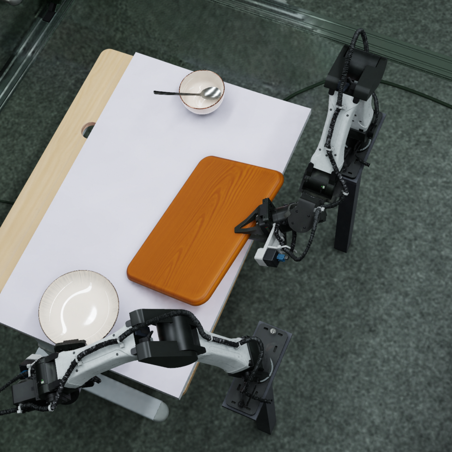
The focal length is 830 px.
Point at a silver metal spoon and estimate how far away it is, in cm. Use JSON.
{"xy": [215, 94], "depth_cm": 211.9}
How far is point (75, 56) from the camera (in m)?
3.04
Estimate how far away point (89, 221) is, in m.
2.02
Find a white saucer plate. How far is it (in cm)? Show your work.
Location: (69, 311)
Edge pixels: (39, 305), (118, 308)
Apparent span = √((118 − 39)² + (308 − 305)²) = 79 px
Physical span ≈ 17.8 cm
Depth = focal length × physical span ÷ apparent span = 830 × 17.8 ÷ 79 = 187.0 cm
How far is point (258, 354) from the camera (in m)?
1.72
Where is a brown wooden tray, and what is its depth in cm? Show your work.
Location: (213, 199)
Edge pixels: (161, 293), (246, 163)
Apparent span = √((246 − 161)² + (293 − 163)²) = 155 px
Physical span ≈ 37.3 cm
Depth = focal length × physical span ÷ apparent span = 830 × 37.3 ÷ 155 = 199.7 cm
